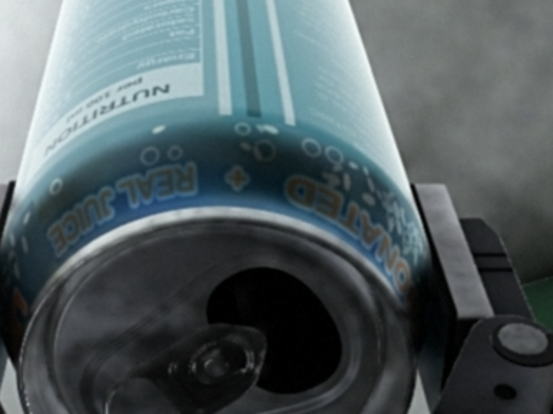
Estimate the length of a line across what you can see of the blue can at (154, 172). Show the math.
Physical size: about 5.6 cm
Edges: (18, 172), (405, 172)
Size in pixels = 405 - 18 = 387 px
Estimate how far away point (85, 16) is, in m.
0.20
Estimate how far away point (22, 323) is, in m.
0.15
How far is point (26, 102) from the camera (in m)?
0.33
